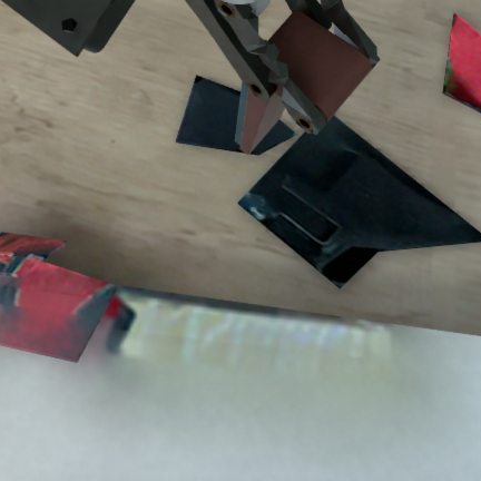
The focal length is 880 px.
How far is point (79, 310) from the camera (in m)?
0.39
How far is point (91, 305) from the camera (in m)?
0.39
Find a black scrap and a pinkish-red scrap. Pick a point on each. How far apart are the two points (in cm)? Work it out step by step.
Black scrap: at (347, 204), depth ~ 44.9 cm
Pinkish-red scrap: at (475, 60), depth ~ 46.6 cm
Difference in the image plane ~ 10.6 cm
Depth difference = 46.6 - 44.9 = 1.7 cm
Total distance = sqrt(difference in the image plane**2 + depth difference**2) = sqrt(10.6**2 + 1.7**2) = 10.7 cm
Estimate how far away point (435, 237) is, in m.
0.44
